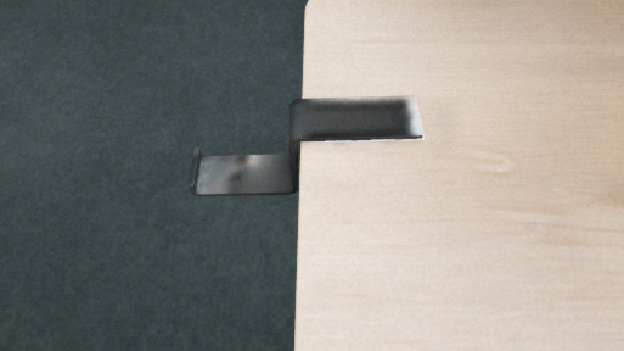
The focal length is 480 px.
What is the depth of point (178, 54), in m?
1.121
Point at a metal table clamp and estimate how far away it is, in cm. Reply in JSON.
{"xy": [321, 116], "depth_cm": 17.3}
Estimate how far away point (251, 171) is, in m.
0.202
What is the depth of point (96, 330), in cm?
73.0
